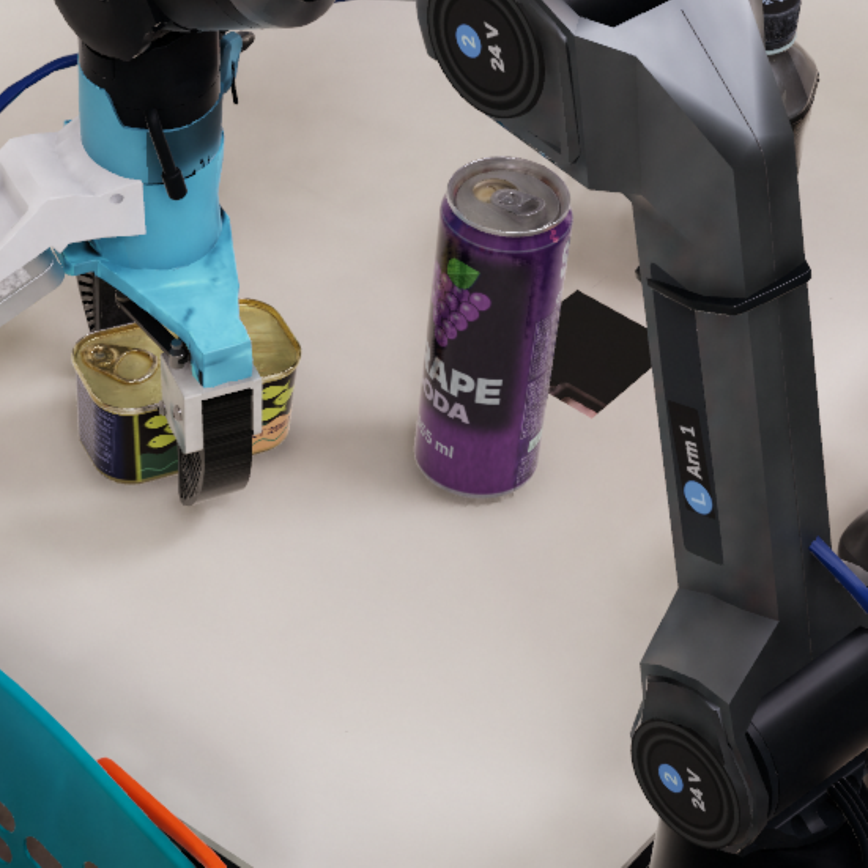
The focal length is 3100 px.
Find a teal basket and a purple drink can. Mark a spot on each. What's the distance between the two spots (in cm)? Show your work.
Teal basket: pixel (27, 747), depth: about 119.6 cm
Purple drink can: pixel (497, 377), depth: about 134.0 cm
Gap across the image: about 23.5 cm
Depth gap = 134.0 - 119.6 = 14.4 cm
Distance = sqrt(gap across the image^2 + depth gap^2) = sqrt(23.5^2 + 14.4^2) = 27.6 cm
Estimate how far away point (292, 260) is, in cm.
151.4
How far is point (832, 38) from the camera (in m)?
1.689
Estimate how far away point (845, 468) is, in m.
1.426
